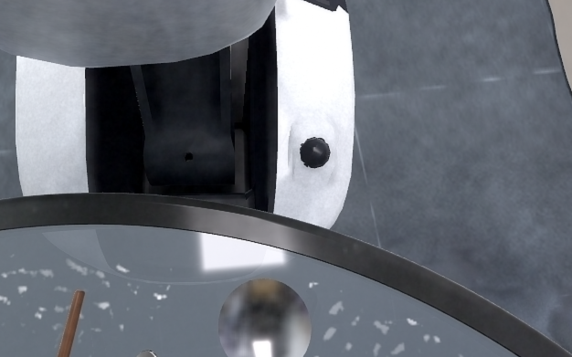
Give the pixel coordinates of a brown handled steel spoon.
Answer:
(274, 311)

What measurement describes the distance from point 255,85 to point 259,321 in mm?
549

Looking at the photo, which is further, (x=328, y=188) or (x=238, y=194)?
(x=238, y=194)

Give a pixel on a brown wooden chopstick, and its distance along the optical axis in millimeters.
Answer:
(78, 300), 146 millimeters

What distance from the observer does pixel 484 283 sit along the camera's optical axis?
0.95 metres

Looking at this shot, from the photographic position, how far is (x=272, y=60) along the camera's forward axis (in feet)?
1.90

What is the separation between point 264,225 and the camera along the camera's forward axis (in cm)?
17.5

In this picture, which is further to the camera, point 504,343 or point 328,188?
point 328,188

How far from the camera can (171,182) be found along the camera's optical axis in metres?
0.66

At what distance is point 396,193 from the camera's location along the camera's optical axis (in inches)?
38.07

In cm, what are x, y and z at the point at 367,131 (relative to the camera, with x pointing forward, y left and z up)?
(99.3, -21.1, 12.2)

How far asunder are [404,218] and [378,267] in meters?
0.82

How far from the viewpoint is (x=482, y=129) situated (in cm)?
104.5

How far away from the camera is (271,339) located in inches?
6.37

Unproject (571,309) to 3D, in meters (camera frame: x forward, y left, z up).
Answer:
(0.970, -0.705, -0.339)

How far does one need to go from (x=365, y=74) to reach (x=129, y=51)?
95.5cm

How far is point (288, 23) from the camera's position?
0.60 metres

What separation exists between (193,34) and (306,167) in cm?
40.8

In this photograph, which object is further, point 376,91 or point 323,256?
point 376,91
